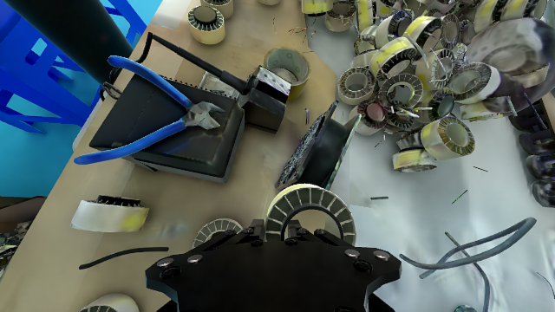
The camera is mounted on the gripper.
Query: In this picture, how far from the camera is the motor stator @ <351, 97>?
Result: 34.6 cm.
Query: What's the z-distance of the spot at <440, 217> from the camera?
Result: 34.3 cm.
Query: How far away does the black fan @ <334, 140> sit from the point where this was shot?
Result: 20.5 cm.
